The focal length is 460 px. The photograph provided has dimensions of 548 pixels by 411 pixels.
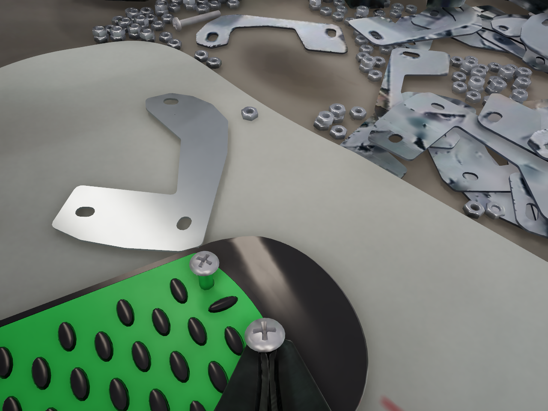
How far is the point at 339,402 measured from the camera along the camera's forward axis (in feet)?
0.367

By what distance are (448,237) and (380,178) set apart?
3.6cm

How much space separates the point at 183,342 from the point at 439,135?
140 mm

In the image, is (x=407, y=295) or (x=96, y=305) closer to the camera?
(x=96, y=305)

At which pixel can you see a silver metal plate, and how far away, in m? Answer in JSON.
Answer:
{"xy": [395, 37], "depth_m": 0.259}

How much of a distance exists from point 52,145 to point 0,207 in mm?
36

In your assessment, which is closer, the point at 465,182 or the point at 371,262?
the point at 371,262

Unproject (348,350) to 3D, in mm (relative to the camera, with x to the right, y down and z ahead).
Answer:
(19, 38, 120)

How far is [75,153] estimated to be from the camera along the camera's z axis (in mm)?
192

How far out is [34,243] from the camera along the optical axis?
161 millimetres

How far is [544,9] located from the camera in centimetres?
27.6

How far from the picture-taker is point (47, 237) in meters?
0.163

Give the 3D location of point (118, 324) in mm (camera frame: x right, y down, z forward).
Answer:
(-41, 31, 122)

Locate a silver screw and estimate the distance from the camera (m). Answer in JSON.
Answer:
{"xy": [257, 337], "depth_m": 0.088}

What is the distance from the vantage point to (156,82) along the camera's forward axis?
0.744 feet

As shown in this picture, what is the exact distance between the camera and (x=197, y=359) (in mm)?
117

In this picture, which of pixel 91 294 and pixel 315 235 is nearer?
pixel 91 294

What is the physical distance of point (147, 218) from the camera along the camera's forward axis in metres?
0.167

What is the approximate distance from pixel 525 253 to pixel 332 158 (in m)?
0.082
